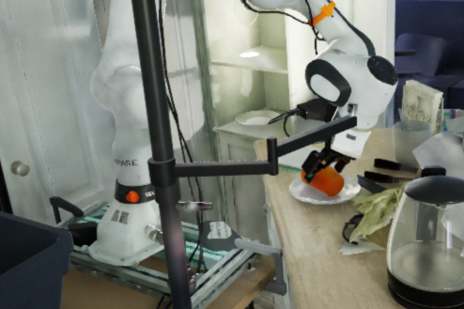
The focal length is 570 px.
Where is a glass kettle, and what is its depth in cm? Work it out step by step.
Position in the image: (422, 256)
Endpoints: (431, 307), (439, 165)
Apparent size = √((439 − 431)² + (307 − 165)²) = 142 px
Physical size ≈ 23.6 cm
Depth = focal length × physical size ÷ apparent size = 570 × 23.6 ÷ 142 = 94.7 cm
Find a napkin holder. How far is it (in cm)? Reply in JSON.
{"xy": [417, 87], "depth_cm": 158.8}
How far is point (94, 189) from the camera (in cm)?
198.1
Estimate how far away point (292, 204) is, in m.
1.345
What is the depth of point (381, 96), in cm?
109.8
